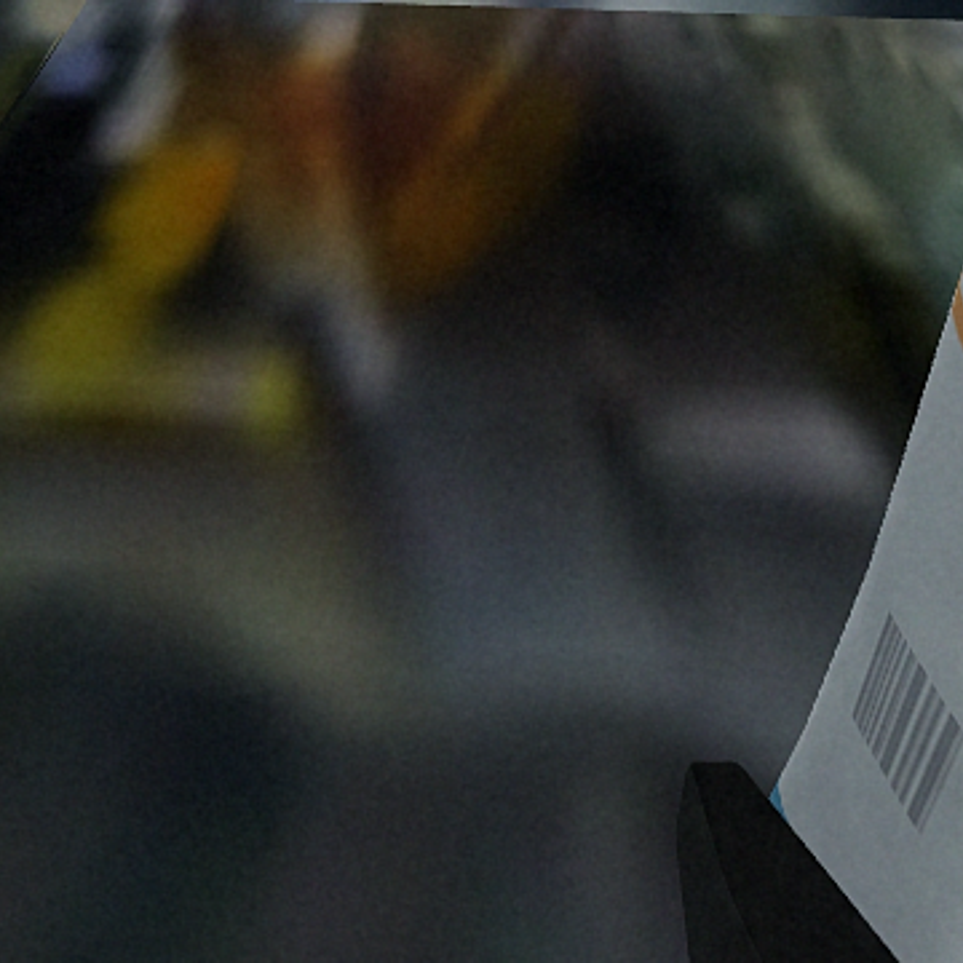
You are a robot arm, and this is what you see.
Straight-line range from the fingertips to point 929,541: 3 inches.
